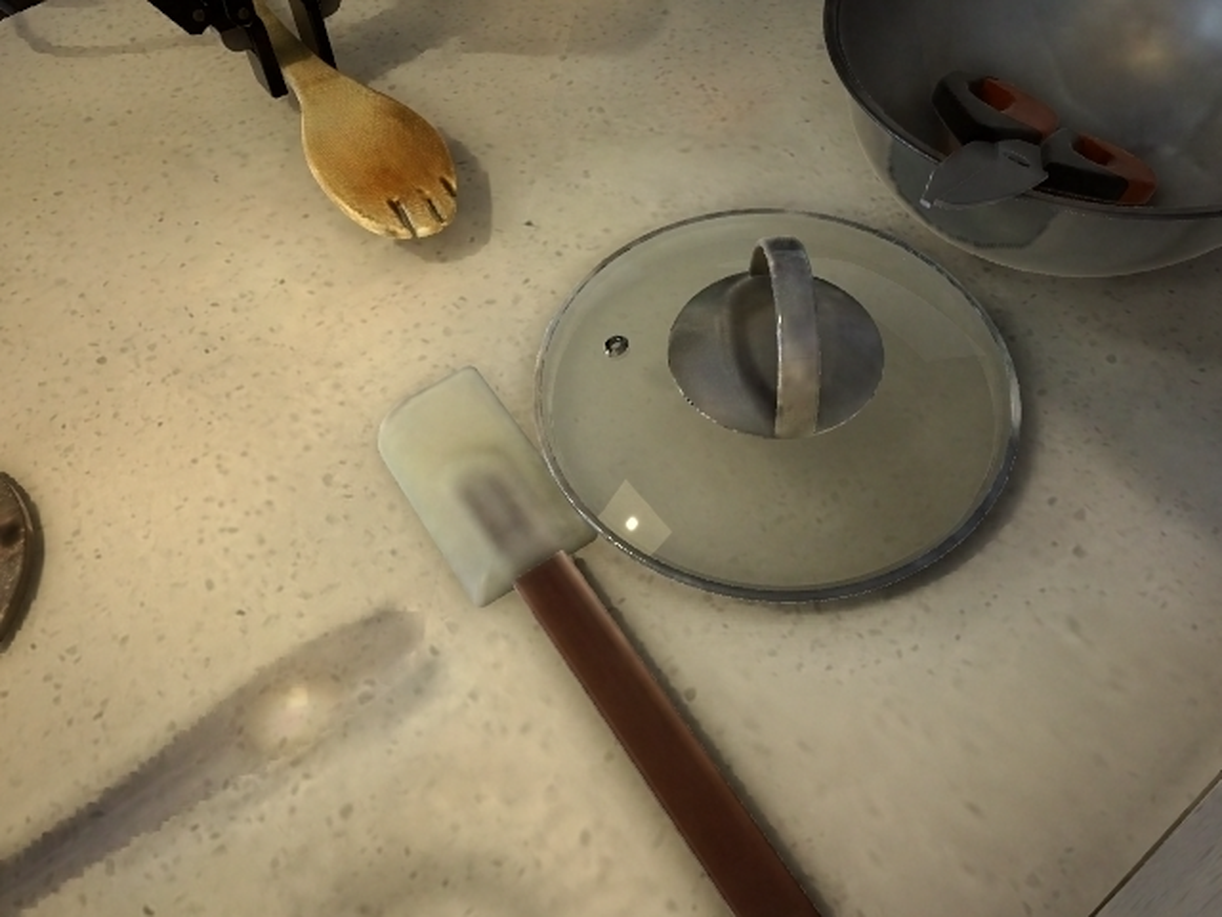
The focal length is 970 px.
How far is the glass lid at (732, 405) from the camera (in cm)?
34.0
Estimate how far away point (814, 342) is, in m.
0.298
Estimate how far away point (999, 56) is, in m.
0.429
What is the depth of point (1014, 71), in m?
0.429
